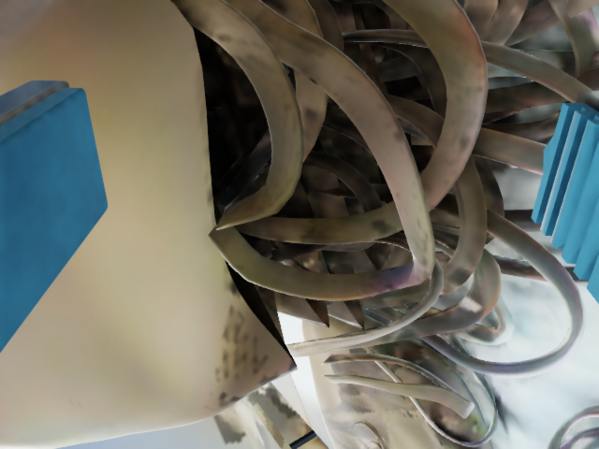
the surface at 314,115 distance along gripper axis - 8.2 in
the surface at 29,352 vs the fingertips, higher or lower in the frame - lower
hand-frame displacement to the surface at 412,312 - 2.7 in to the right; 7.3 in down; 7.2 in forward
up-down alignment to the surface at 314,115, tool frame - 2.3 in down
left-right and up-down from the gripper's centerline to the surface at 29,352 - 7.6 in to the left; 8.6 in down
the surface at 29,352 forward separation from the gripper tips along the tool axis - 7.0 in
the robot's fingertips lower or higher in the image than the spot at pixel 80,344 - higher
